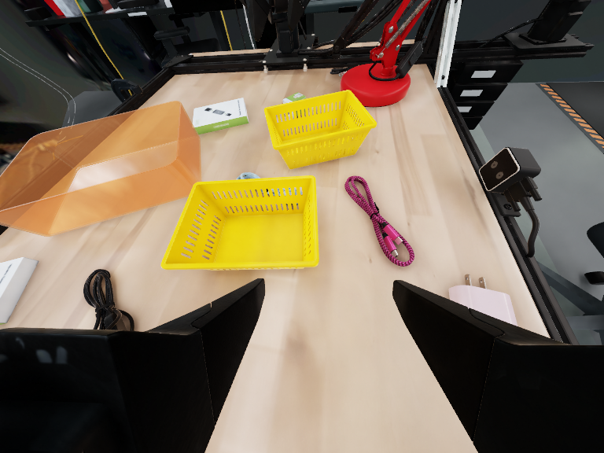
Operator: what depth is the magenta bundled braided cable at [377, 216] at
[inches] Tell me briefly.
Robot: Somewhere near 9.2 inches.
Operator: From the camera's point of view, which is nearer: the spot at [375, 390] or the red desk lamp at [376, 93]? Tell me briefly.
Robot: The spot at [375, 390] is nearer the lens.
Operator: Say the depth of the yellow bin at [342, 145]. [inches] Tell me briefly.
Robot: It's about 11.2 inches away.
